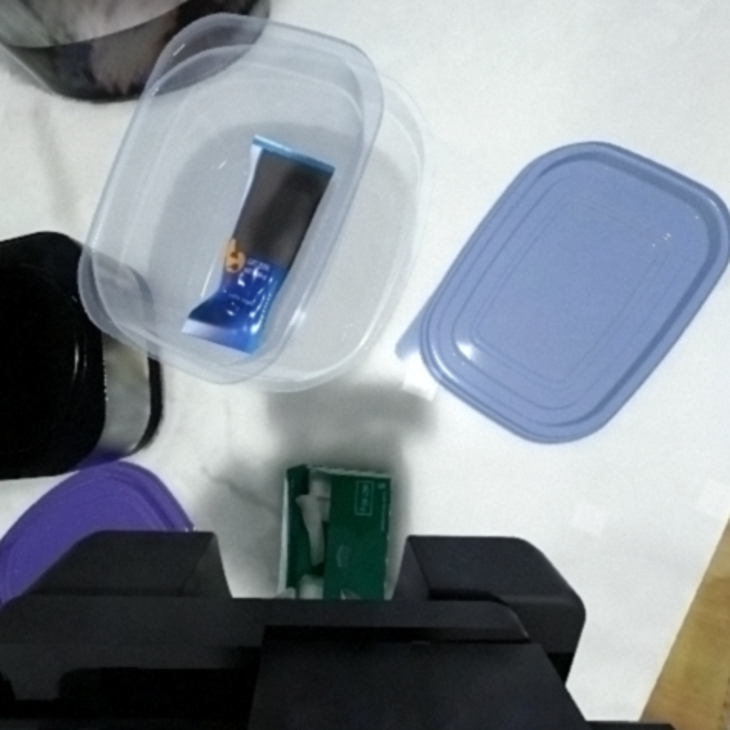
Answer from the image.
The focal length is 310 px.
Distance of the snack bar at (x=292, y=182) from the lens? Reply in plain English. Seen from the camera, the snack bar at (x=292, y=182) lies at a depth of 18.5cm.
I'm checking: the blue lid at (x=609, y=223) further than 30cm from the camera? Nope
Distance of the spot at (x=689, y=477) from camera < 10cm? Nope
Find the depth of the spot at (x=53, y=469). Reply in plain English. The spot at (x=53, y=469) lies at roughly 14.9cm from the camera.
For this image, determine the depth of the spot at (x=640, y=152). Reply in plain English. In camera coordinates, the spot at (x=640, y=152) has a depth of 19.5cm.
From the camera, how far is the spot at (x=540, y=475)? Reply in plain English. The distance from the camera to the spot at (x=540, y=475) is 18.1cm.
